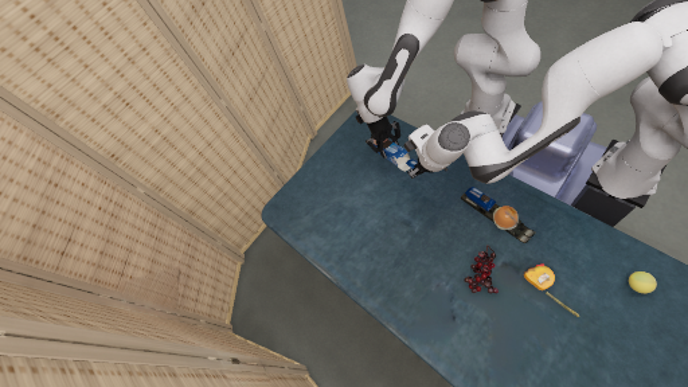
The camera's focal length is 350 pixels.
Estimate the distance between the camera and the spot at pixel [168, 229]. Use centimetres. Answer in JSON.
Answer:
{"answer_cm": 154.3}
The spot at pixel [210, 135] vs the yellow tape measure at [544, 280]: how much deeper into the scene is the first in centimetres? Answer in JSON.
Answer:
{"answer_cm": 50.2}
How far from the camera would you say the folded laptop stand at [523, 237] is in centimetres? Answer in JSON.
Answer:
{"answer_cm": 115.1}
